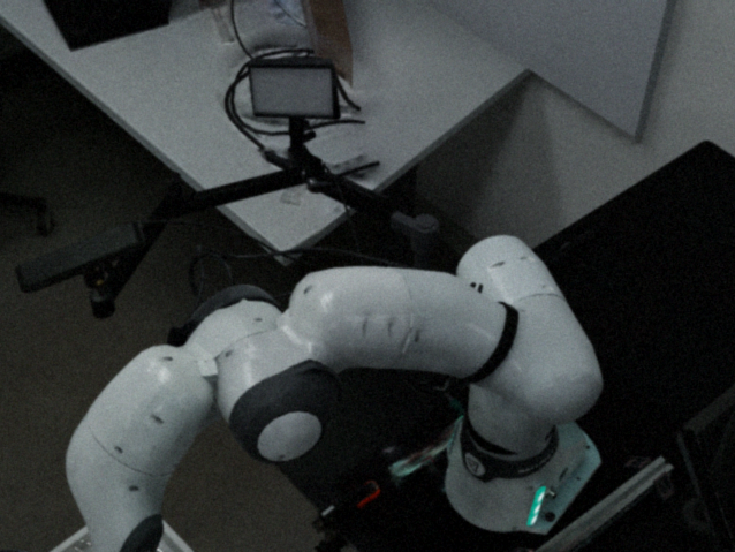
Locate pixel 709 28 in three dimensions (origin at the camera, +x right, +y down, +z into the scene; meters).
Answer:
(0.639, -0.463, 2.342)

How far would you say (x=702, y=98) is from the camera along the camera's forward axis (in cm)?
244.0

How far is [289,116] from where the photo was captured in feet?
6.34

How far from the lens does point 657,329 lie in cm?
196.6

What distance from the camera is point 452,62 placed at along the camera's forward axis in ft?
8.98

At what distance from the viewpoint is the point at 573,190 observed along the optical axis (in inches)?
113.24

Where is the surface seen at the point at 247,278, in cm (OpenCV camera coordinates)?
(-31.5, 0.6, 327.6)

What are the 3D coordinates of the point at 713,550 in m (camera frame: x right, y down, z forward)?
(0.469, 0.371, 1.694)

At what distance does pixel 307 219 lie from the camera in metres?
2.40

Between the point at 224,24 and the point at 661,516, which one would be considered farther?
the point at 224,24

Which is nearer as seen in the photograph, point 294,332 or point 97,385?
point 294,332

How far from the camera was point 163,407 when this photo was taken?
4.118 ft

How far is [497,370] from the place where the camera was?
1366 mm

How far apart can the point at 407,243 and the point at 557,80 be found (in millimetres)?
552

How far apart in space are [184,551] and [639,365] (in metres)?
0.74

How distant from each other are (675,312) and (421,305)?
31.52 inches

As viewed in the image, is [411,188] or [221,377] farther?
[411,188]

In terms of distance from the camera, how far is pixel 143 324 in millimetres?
3159

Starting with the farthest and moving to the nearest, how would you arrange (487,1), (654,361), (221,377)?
(487,1)
(654,361)
(221,377)

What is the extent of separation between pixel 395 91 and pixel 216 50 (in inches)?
16.25

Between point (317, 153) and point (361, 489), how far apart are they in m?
0.98

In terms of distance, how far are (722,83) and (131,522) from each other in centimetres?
155.4

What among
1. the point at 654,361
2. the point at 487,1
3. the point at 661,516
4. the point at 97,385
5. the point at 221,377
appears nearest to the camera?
the point at 221,377
